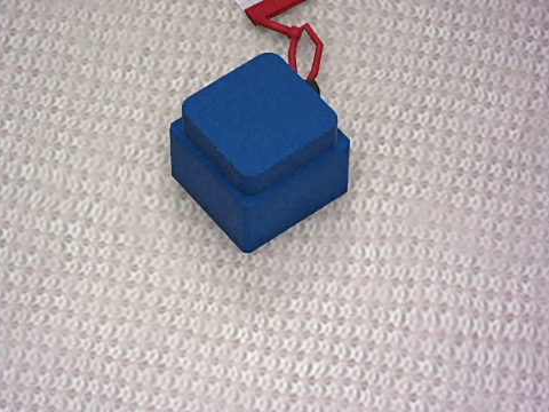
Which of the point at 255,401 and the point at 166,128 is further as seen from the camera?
the point at 166,128

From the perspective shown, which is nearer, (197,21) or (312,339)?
(312,339)

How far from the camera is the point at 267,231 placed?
1.278m

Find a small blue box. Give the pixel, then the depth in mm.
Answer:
(246, 141), 1253 mm

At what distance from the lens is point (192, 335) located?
1257 millimetres

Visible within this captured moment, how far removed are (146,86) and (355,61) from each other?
0.100m

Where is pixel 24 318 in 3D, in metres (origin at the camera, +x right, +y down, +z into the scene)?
(-0.111, 0.050, 1.261)

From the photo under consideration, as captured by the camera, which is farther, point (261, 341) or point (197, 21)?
point (197, 21)

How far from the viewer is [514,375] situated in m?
1.245

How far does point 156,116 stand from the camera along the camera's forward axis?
1328mm

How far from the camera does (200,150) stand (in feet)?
4.161

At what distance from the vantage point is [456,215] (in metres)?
1.296

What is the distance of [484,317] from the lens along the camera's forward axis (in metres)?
1.263

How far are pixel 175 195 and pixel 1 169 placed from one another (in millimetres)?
82

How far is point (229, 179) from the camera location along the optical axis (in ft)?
4.125

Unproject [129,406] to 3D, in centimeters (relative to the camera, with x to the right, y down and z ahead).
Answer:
(-6.3, 8.8, 123.5)

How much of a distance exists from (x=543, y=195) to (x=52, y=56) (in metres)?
0.244

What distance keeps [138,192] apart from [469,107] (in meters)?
0.162
